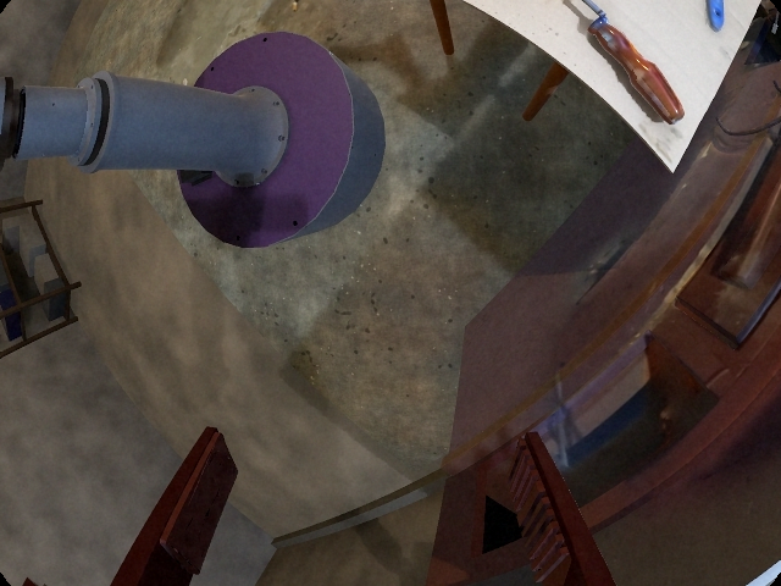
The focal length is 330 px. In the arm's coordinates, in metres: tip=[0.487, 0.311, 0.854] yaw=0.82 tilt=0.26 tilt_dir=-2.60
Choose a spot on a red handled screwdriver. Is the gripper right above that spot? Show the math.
Red handled screwdriver: pixel (652, 88)
Where the gripper would land: (464, 220)
Offset right in the image ≈ 0.181 m
Offset up in the image ≈ 0.190 m
Image right, in the arm's axes = (cos(yaw), sin(yaw)) = (cos(0.82), sin(0.82)) = (0.682, 0.731)
Image up, in the arm's axes = (-sin(yaw), cos(yaw)) = (-0.731, 0.682)
Move = offset right × image right + offset up × image up = 0.181 × (0.682, 0.731) + 0.190 × (-0.731, 0.682) = (-0.015, 0.262) m
Goal = tip + move = (0.487, 0.311) + (-0.015, 0.262) = (0.472, 0.573) m
Length of the move = √((-0.015)² + 0.262²) = 0.262 m
Lined up (within 0.02 m)? 0.262 ≥ 0.02, so no
